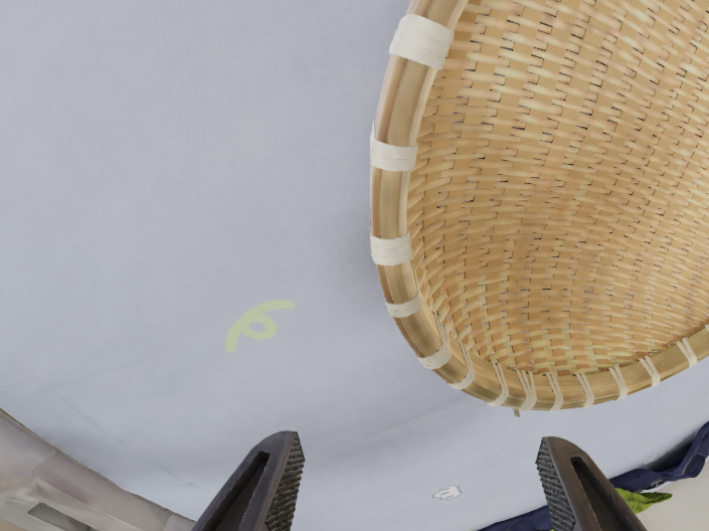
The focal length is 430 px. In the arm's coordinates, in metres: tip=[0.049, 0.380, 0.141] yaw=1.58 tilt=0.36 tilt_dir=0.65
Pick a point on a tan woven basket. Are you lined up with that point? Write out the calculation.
Tan woven basket: at (409, 83)
Going straight down, the gripper lands at: (356, 177)
Offset right in the picture ≈ 0.009 m
Offset up in the picture ≈ 0.064 m
Picture right, in the arm's axes = (cos(yaw), sin(yaw)) = (cos(1.58), sin(1.58)) = (-0.009, 1.000)
Picture up, in the arm's axes = (-sin(yaw), cos(yaw)) = (-1.000, -0.009)
Move = offset right × picture right + offset up × picture up = 0.009 × (-0.009, 1.000) + 0.064 × (-1.000, -0.009) = (-0.064, 0.008) m
Target = tip + move = (0.049, 0.380) + (-0.064, 0.008) = (-0.015, 0.388) m
Length of the move = √((-0.064)² + 0.008²) = 0.064 m
Lined up (within 0.02 m)? 0.064 ≥ 0.02, so no
